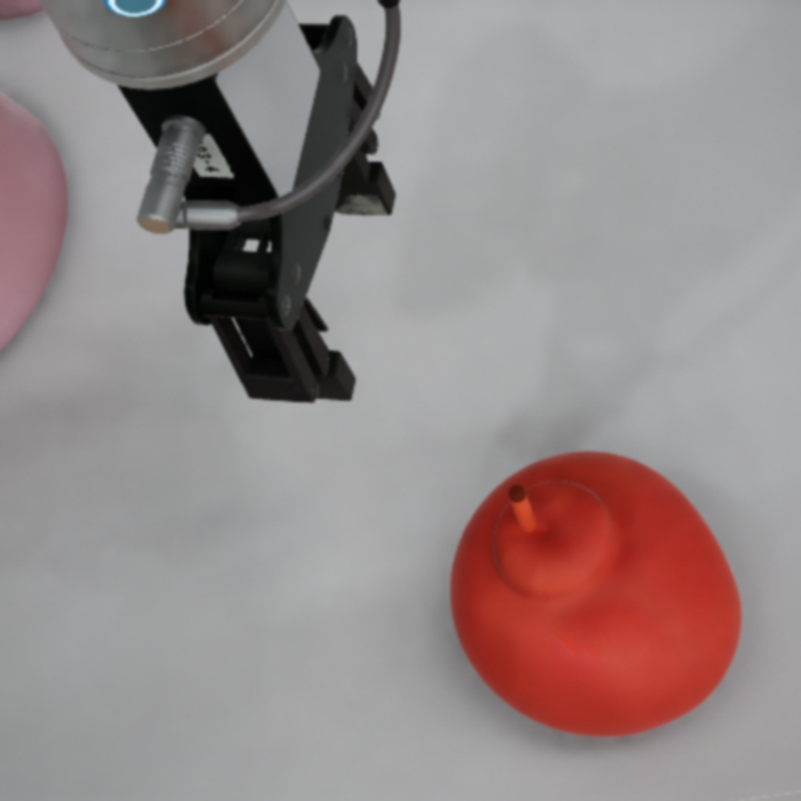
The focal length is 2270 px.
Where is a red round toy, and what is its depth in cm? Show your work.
Location: (574, 626)
Edge pixels: (525, 465), (656, 727)
Span in pixels = sqrt((656 - 525)^2 + (727 - 465)^2) = 293 px
Physical span: about 8.3 cm
Distance = focal length * physical span / span in pixels = 2270 * 8.3 / 293 = 64.3 cm
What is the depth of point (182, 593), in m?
0.76
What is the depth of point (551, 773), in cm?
68.2
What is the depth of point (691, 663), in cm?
63.5
